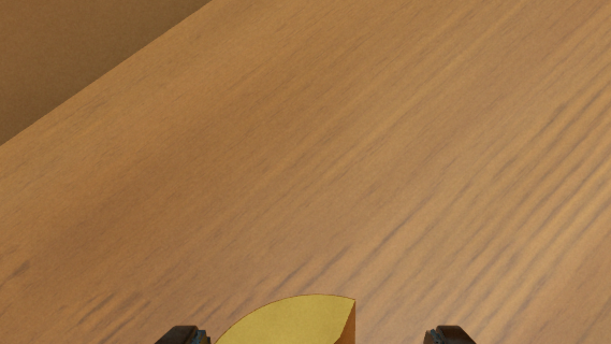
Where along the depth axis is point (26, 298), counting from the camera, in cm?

23.2 cm.

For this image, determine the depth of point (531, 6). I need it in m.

0.269 m.

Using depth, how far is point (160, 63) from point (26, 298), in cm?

10.4 cm.

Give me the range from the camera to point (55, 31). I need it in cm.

26.8 cm.

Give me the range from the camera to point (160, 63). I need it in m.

0.287 m.

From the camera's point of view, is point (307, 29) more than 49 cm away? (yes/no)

No.

